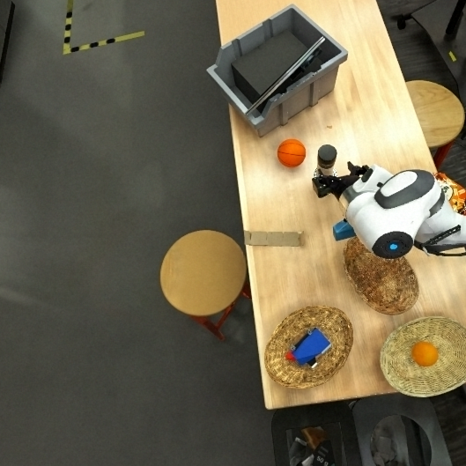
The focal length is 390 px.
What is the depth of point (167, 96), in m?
2.68
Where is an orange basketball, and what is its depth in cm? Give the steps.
Pixel: (288, 151)
Edge pixels: (291, 138), (291, 167)
Span in pixels = 167 − 138 = 29 px
Physical span ≈ 8.6 cm
Distance from the camera = focal length × physical span ÷ span in pixels = 390 × 8.6 ÷ 29 = 115.7 cm
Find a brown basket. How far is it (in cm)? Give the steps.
Pixel: (352, 277)
Edge pixels: (343, 264), (418, 294)
Span in pixels = √((418 − 343)² + (294 − 264)²) = 81 px
Physical span ≈ 19.6 cm
Distance from the camera = focal length × physical span ÷ span in pixels = 390 × 19.6 ÷ 81 = 94.4 cm
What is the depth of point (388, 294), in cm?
102.0
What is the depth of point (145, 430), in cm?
186.8
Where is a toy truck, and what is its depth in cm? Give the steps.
Pixel: (313, 348)
Edge pixels: (297, 361), (323, 335)
Span in pixels = √((323 − 297)² + (361 − 335)²) = 37 px
Physical span ≈ 8.7 cm
Distance from the camera = focal length × physical span ÷ span in pixels = 390 × 8.7 ÷ 37 = 91.7 cm
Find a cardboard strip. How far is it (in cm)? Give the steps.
Pixel: (270, 239)
Edge pixels: (244, 238), (302, 238)
Span in pixels = 302 − 244 = 58 px
Physical span ≈ 16.8 cm
Distance from the camera = focal length × physical span ÷ span in pixels = 390 × 16.8 ÷ 58 = 113.0 cm
